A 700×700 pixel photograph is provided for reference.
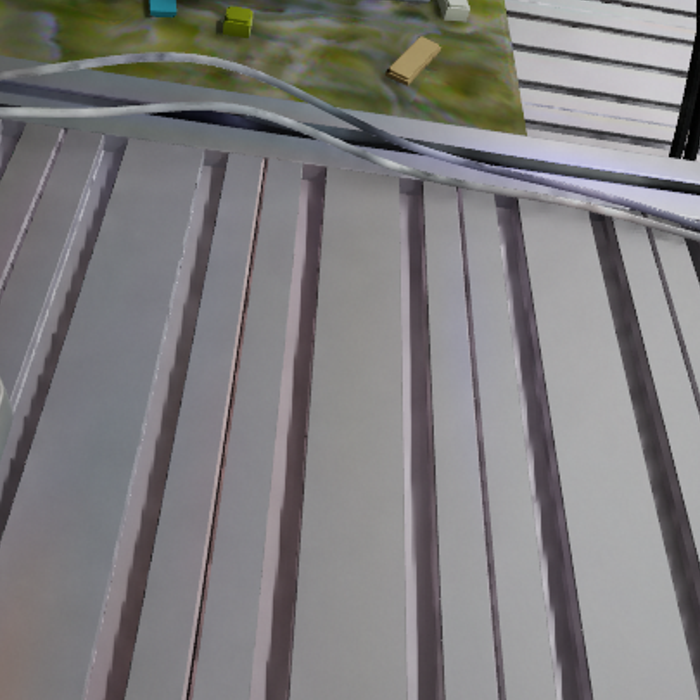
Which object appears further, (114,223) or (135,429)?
(114,223)

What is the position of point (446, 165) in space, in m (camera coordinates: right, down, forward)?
(0.041, -0.078, 0.362)

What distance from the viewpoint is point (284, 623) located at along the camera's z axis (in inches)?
9.91

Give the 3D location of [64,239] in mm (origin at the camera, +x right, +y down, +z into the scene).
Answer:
(-100, -39, 304)

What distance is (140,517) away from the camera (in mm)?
261

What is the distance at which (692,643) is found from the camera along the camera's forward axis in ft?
0.882

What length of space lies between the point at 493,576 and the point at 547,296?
0.367 feet

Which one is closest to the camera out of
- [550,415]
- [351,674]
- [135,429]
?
[351,674]

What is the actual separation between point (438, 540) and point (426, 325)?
0.263ft

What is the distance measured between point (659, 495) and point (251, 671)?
144mm

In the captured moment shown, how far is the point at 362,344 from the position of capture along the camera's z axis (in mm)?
300

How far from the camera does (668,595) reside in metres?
0.266

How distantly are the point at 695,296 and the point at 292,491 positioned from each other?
17.7 cm

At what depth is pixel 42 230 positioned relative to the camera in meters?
0.304

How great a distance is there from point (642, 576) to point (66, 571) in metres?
0.163

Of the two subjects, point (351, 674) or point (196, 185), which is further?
point (196, 185)

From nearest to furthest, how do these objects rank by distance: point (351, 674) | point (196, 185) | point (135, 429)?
point (351, 674)
point (135, 429)
point (196, 185)

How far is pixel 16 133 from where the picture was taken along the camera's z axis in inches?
13.38

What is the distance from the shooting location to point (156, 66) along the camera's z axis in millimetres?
478

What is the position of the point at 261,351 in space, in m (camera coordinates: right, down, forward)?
(-0.029, 0.000, 0.291)

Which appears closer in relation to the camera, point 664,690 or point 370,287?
point 664,690

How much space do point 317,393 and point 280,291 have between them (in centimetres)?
4.3

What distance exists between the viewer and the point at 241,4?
52.9cm
